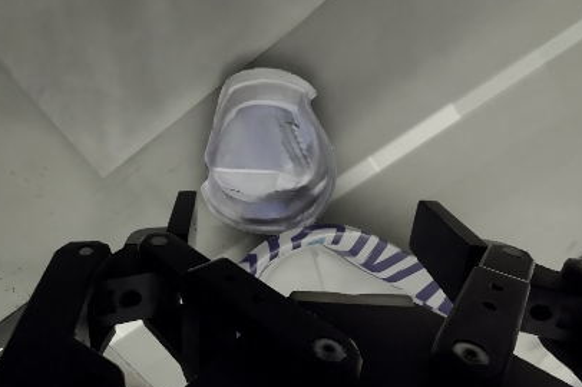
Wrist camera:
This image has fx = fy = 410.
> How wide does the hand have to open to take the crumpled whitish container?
about 6.8 centimeters
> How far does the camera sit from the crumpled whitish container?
about 21.9 centimeters
